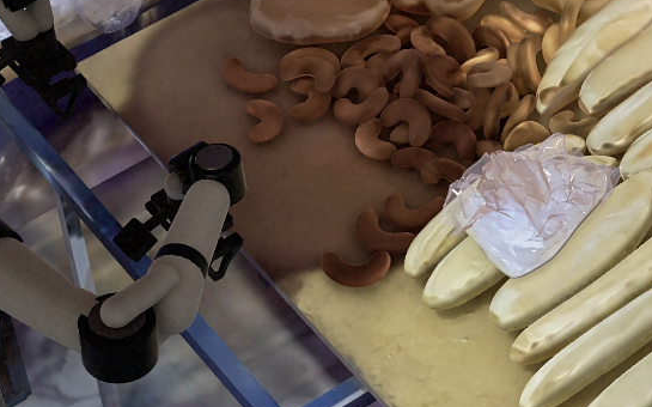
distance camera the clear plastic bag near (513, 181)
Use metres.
2.76
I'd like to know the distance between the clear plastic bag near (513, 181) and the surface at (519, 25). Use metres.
0.43
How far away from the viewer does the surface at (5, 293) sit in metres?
2.30
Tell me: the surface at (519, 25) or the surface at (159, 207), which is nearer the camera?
surface at (159, 207)
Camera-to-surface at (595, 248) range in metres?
2.77
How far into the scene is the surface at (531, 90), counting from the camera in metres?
3.05
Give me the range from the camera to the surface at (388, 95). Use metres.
3.04
